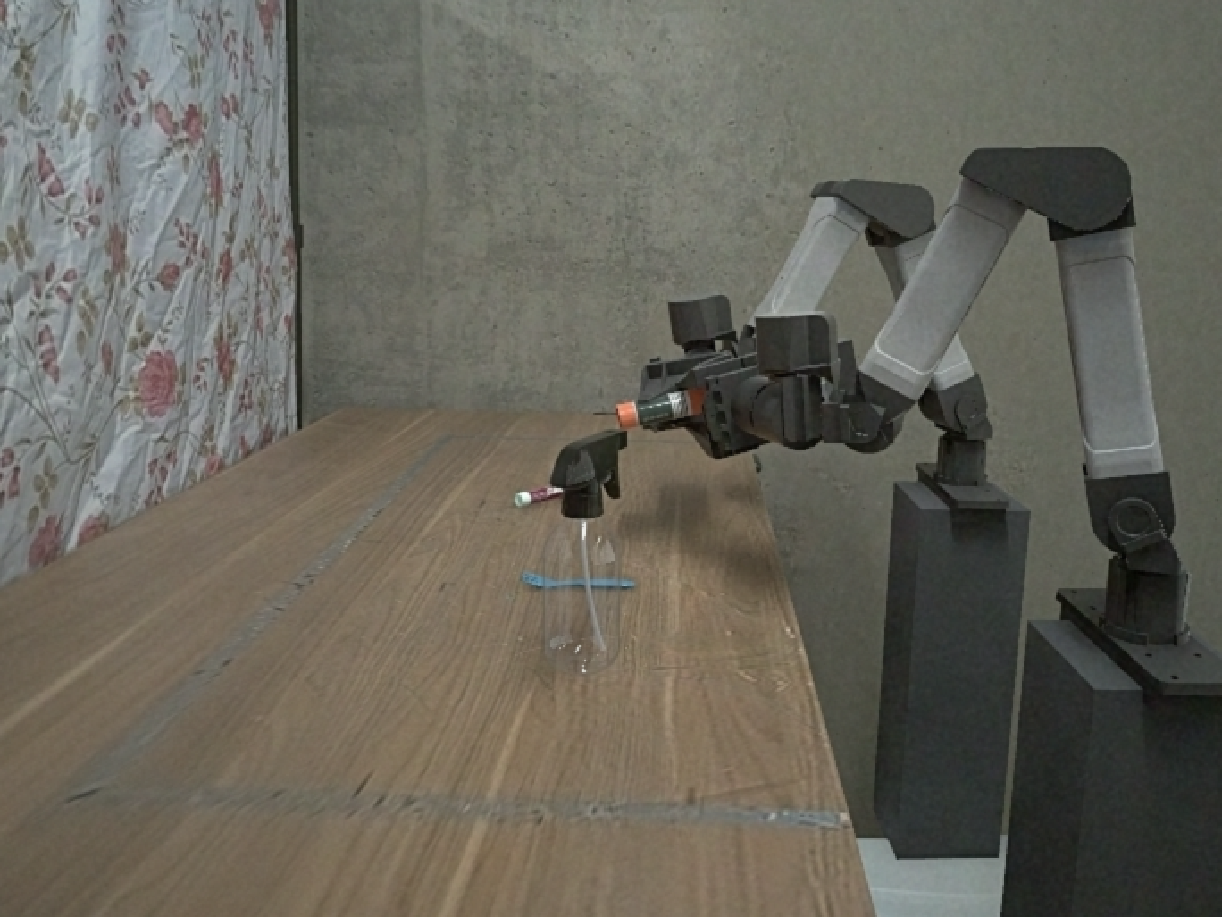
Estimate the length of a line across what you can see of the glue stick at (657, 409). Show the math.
Actual span ≈ 7.8 cm
Edges: (618, 418), (691, 402)
Apparent span = √((691 - 618)² + (418 - 402)²) = 75 px
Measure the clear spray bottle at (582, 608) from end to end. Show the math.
Actual span ≈ 12.0 cm
Edges: (582, 518), (582, 675)
Apparent span = 675 - 518 = 157 px
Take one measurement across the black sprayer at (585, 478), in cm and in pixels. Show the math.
Actual span ≈ 6.4 cm
Edges: (580, 518), (591, 434)
Apparent span = √((591 - 580)² + (518 - 434)²) = 85 px
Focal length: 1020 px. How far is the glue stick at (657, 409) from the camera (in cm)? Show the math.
Depth = focal length · actual span / apparent span = 1020 · 7.8 / 75 = 106.1 cm
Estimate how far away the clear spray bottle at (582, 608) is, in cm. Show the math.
Depth = focal length · actual span / apparent span = 1020 · 12.0 / 157 = 78.0 cm
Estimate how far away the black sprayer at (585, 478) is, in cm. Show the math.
Depth = focal length · actual span / apparent span = 1020 · 6.4 / 85 = 76.8 cm
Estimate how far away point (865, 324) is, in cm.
181.7
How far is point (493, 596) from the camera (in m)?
0.94
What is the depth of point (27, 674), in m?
0.76
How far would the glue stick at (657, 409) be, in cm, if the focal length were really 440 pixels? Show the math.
Depth = focal length · actual span / apparent span = 440 · 7.8 / 75 = 45.8 cm
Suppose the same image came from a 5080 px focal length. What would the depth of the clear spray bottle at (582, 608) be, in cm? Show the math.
Depth = focal length · actual span / apparent span = 5080 · 12.0 / 157 = 388.3 cm
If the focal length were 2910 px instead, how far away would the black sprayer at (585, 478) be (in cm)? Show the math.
Depth = focal length · actual span / apparent span = 2910 · 6.4 / 85 = 219.1 cm
